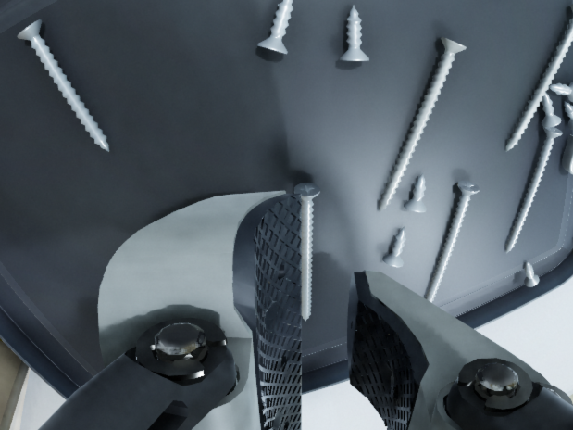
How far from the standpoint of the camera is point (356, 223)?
0.346 ft

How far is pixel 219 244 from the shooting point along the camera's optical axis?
0.150 feet

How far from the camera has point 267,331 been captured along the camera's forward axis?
58 mm

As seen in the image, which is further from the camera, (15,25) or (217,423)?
(15,25)

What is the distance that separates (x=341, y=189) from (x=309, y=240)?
15 mm

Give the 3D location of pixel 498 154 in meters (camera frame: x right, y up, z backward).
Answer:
(0.061, 0.017, -0.101)

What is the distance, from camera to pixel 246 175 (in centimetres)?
9.3

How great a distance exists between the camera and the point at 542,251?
12.8 centimetres

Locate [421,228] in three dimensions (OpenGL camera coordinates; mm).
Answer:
(40, -4, -110)

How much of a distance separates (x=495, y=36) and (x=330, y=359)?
0.12 meters

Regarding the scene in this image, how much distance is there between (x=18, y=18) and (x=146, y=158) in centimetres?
4.5

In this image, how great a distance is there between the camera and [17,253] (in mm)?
95

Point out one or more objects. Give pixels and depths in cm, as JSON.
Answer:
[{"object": "long silver screw", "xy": [400, 167], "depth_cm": 9.4}]

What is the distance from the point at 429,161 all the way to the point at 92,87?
8.5cm

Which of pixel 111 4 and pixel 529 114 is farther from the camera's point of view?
pixel 529 114

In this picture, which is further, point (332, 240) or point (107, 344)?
point (332, 240)

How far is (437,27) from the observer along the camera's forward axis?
0.259 ft

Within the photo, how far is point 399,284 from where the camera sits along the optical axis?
0.07m
